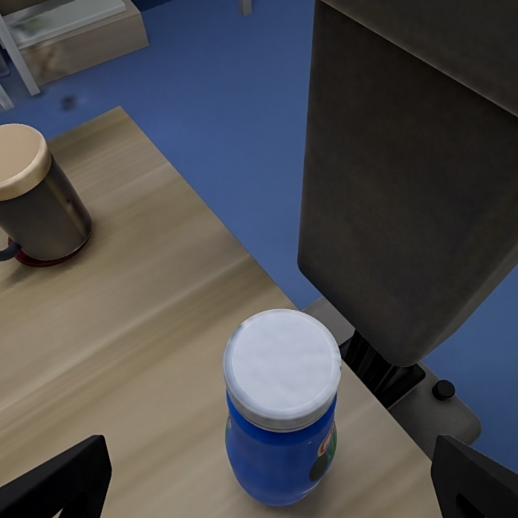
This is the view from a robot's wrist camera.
You point straight at the cup near (10,152) after moving 23 cm left and 7 cm up.
Aiming the tool tip at the spot at (334,230) without moving forward requires 5 cm right and 1 cm up.
For a straight-on approach to the spot at (325,168), shift the end effector 4 cm right and 6 cm up.
